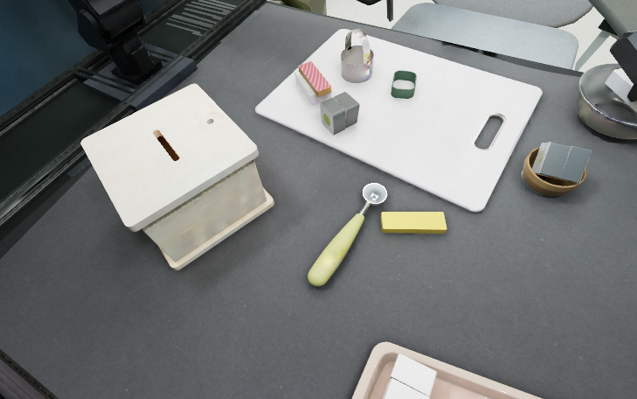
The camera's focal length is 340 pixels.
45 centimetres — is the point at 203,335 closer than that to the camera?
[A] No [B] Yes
[B]

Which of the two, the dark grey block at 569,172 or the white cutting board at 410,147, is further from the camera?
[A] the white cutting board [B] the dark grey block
[A]

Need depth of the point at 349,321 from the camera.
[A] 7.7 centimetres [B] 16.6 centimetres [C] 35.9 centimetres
[C]

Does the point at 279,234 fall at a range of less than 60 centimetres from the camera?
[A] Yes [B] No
[A]

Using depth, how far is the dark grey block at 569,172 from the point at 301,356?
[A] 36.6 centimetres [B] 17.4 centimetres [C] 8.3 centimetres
[A]

